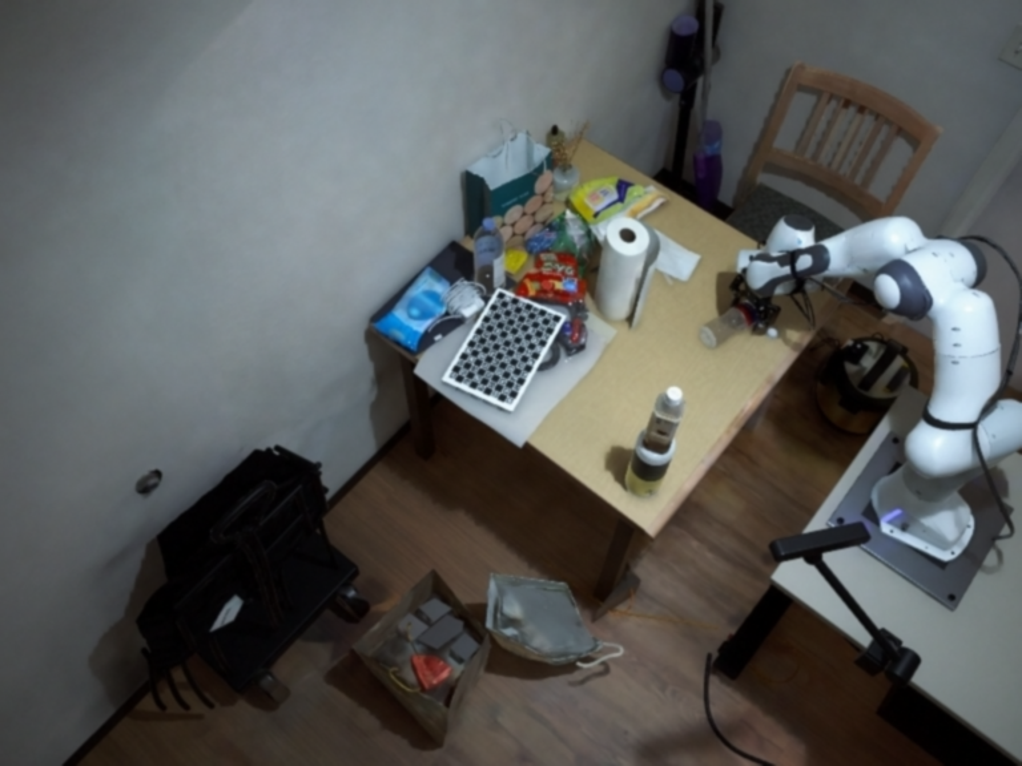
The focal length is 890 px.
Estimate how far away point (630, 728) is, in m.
2.571
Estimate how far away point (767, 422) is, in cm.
307.3
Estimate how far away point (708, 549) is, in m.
2.841
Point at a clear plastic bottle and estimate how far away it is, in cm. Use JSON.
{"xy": [709, 330], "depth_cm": 226.9}
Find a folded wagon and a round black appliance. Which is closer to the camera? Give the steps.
Folded wagon: at (234, 557), depth ~ 207.6 cm
Round black appliance: at (856, 381), depth ~ 288.3 cm
Comparison: 207.6 < 288.3
Closer: folded wagon
